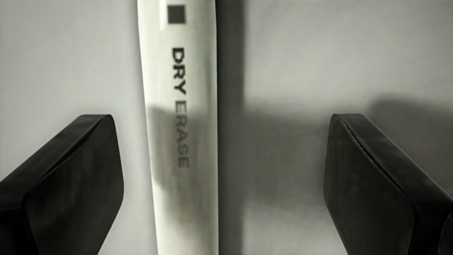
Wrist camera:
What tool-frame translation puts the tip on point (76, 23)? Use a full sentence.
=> The TCP reaches point (76, 23) after a tool-frame translation of 1.5 inches left, 1.0 inches up and 0.9 inches forward.
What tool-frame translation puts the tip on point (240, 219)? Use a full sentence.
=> The TCP reaches point (240, 219) after a tool-frame translation of 0.2 inches right, 1.5 inches down and 0.9 inches forward.
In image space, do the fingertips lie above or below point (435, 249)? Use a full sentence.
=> The fingertips appear above point (435, 249) in the image.
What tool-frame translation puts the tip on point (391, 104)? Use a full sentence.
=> The TCP reaches point (391, 104) after a tool-frame translation of 1.9 inches right, 0.1 inches up and 0.9 inches forward.
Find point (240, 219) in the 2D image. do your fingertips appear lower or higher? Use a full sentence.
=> In the 2D image, the fingertips appear higher than point (240, 219).
